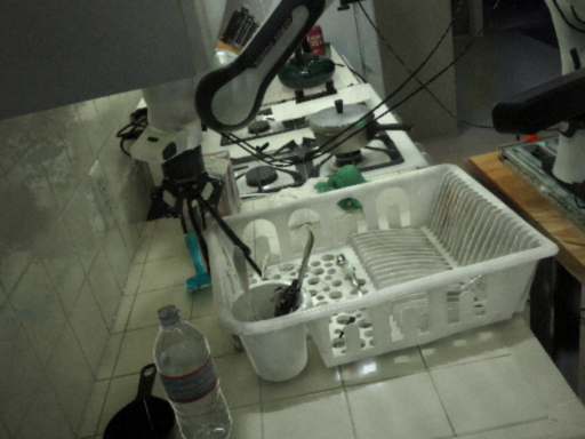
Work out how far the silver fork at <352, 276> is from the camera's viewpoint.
94.2 centimeters from the camera.
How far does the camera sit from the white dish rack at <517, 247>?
It's 81.0 centimeters away.
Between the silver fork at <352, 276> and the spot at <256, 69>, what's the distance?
About 35.3 centimeters, straight-line.
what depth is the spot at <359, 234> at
Somewhere near 103.6 centimeters.
